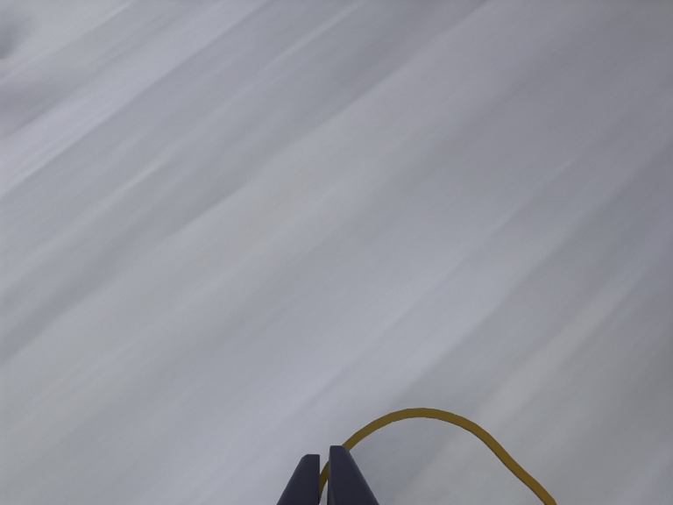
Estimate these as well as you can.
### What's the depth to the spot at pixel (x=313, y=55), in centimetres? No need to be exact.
About 24 centimetres.

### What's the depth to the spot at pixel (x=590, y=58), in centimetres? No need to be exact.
About 25 centimetres.

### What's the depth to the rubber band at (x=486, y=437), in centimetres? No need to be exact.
About 11 centimetres.

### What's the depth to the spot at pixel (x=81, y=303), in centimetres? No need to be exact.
About 20 centimetres.

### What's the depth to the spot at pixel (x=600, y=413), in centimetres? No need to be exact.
About 20 centimetres.

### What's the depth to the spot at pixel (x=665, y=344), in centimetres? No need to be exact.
About 20 centimetres.

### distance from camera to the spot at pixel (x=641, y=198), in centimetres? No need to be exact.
About 22 centimetres.

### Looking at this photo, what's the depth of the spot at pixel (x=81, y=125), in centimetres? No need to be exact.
About 23 centimetres.

